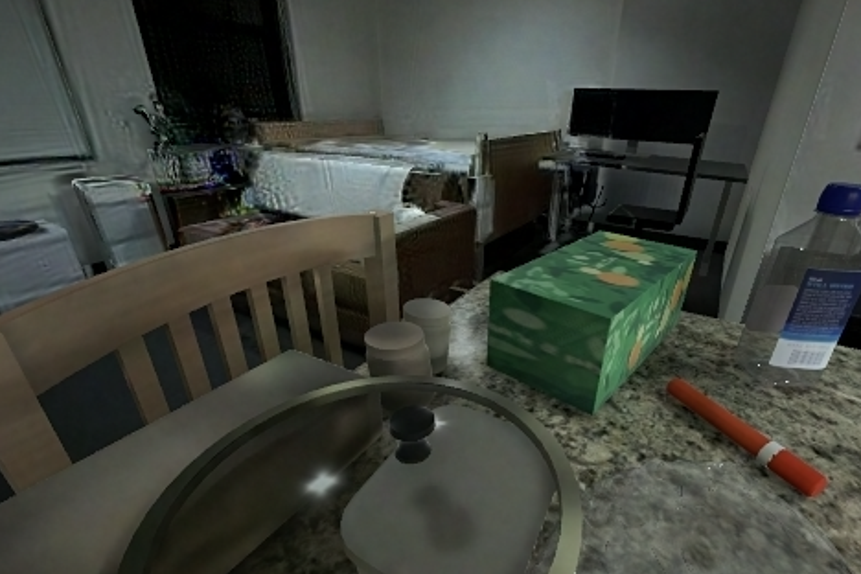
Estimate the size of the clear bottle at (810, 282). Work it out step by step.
True size: about 15.7 cm
Edges: (766, 384), (840, 215)
Size in the image = sqrt((840 - 766)^2 + (384 - 215)^2) = 184 px
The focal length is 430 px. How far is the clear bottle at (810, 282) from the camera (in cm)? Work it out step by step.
Depth = focal length * true size / size in the image = 430 * 15.7 / 184 = 36.7 cm
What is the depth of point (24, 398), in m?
0.320
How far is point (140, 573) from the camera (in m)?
0.169
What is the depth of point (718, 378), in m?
0.424
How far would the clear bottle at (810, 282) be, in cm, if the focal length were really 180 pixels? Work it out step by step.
Depth = focal length * true size / size in the image = 180 * 15.7 / 184 = 15.4 cm
